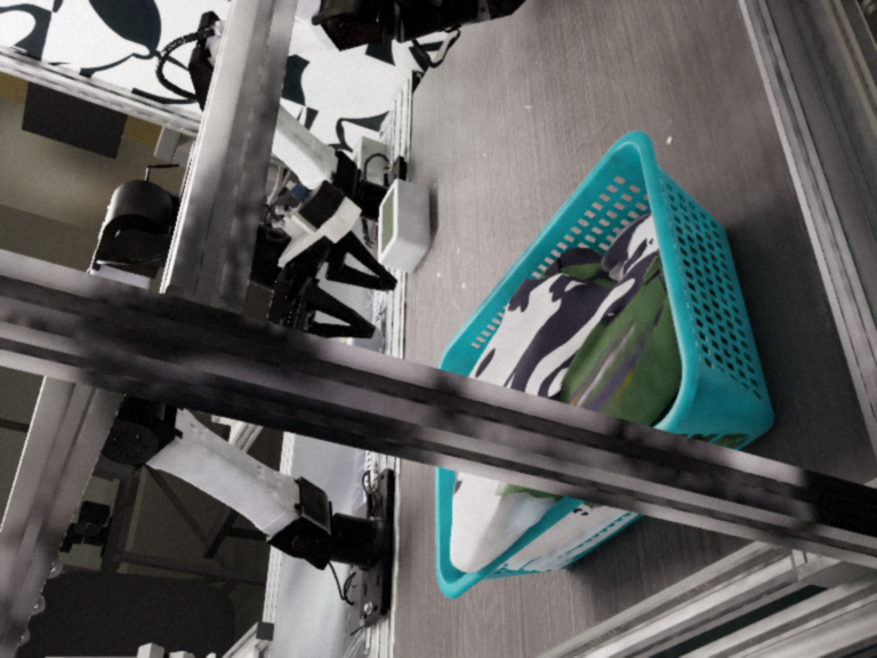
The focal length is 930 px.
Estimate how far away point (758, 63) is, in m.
0.769
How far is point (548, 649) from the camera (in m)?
0.814
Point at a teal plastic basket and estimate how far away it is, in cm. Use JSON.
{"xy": [741, 408], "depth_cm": 60.9}
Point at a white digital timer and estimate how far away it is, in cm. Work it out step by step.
Pixel: (408, 229)
Edge pixels: (403, 270), (406, 181)
Apparent size = sqrt((406 - 403)^2 + (270 - 181)^2) = 89 px
Actual size ≈ 14.1 cm
Distance from the camera = focal length * actual size / apparent size = 930 * 14.1 / 89 = 147.3 cm
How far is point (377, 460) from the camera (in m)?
1.350
